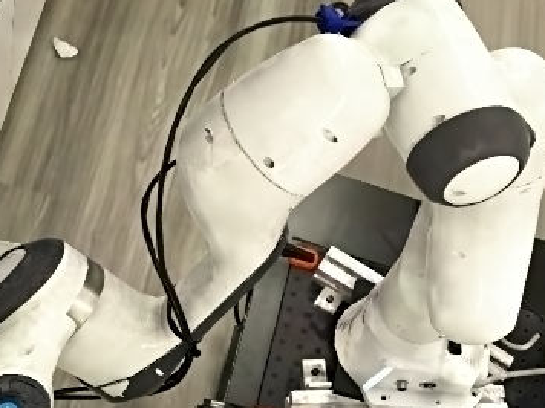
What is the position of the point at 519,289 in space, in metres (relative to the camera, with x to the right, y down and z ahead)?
(0.263, 0.091, 1.150)

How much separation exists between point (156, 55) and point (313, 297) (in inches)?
48.42

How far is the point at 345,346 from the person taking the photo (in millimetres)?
1466

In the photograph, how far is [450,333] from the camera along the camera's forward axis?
45.61 inches

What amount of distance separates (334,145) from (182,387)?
1492 mm

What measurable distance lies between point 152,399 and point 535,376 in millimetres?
920

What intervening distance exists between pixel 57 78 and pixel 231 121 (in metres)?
1.758

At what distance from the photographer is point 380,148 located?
8.818ft

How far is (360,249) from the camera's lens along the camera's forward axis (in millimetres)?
1649

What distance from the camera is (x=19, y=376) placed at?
95.3 cm

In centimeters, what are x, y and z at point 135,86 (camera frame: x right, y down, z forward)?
(-30.5, -26.8, 260.9)

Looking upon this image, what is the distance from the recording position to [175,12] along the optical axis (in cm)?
273.7

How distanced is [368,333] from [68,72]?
4.546ft

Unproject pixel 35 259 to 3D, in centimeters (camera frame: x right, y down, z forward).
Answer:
(-20.0, 4.8, 99.4)

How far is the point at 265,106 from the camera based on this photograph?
34.17 inches

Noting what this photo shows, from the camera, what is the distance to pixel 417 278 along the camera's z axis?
129.3 cm

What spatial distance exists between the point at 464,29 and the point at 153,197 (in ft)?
5.334

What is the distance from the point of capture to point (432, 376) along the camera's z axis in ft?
4.666
